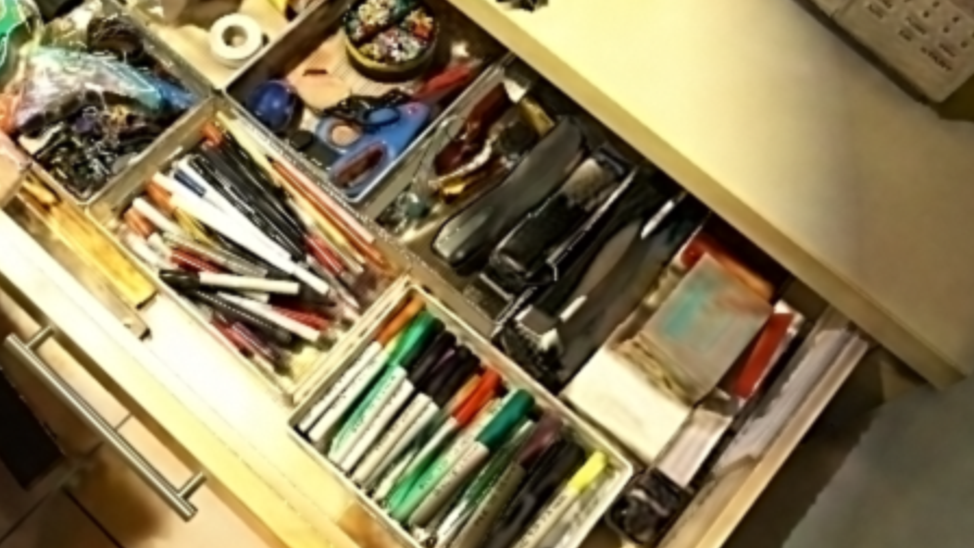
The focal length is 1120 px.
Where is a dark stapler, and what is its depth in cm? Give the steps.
Pixel: (459, 233)
Endpoints: (441, 259), (584, 133)
Size in the image = √((584 - 441)² + (259 - 133)²) = 191 px
Real size ≈ 16.0 cm
Depth = focal length · real size / size in the image = 1120 · 16.0 / 191 = 93.8 cm
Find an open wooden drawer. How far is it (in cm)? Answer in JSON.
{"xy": [246, 453], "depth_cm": 74.9}
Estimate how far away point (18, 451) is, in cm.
146.9
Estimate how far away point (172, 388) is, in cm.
76.2
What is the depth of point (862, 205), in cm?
76.9
